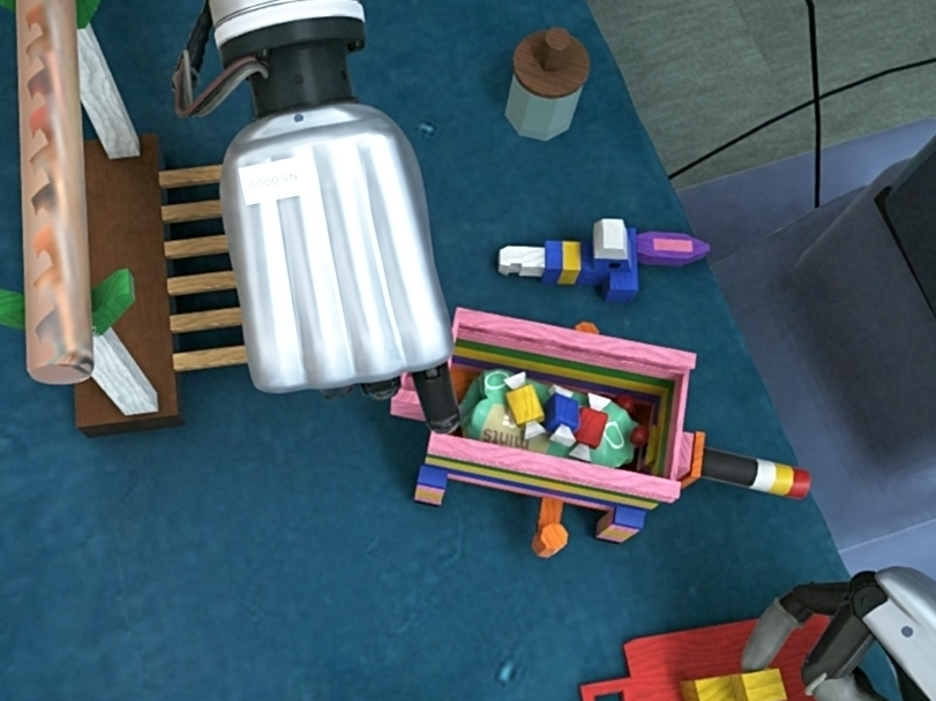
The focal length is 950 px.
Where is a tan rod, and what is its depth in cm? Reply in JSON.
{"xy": [72, 333], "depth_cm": 41.4}
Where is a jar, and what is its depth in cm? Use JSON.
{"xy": [544, 120], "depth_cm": 64.2}
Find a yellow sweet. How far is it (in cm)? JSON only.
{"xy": [529, 402], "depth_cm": 51.5}
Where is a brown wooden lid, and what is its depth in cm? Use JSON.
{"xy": [549, 74], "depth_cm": 61.7}
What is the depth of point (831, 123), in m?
1.528
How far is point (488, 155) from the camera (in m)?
0.660
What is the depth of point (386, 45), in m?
0.686
